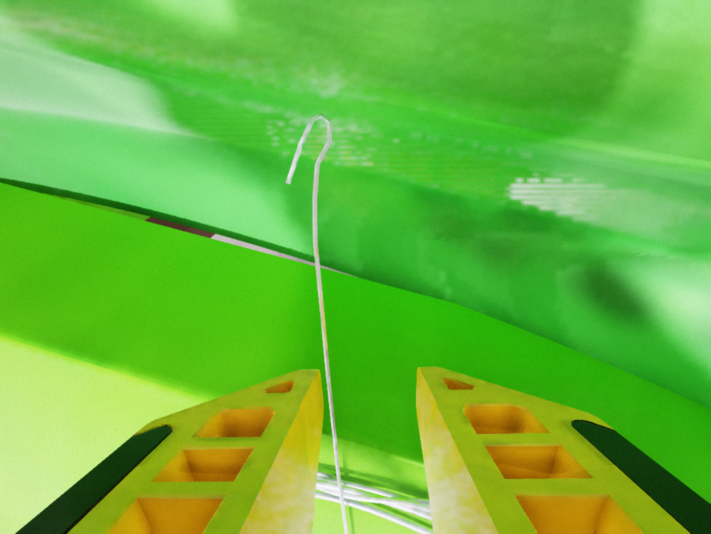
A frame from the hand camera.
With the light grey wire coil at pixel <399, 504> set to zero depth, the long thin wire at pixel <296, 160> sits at -1.4 inches.
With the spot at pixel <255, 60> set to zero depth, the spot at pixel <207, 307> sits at 3.7 inches.
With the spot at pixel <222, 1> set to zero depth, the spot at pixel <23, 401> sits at 3.6 inches.
